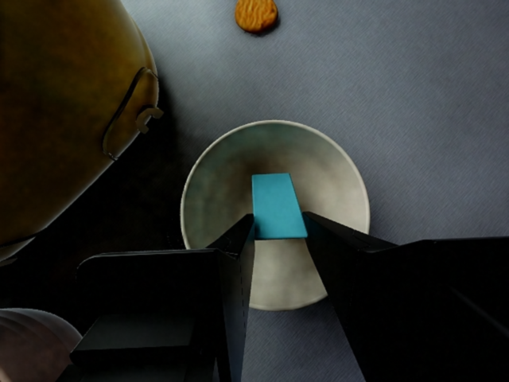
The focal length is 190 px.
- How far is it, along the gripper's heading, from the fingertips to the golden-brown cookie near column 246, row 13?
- 5.3 in
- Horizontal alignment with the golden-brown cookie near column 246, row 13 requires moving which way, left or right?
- Left
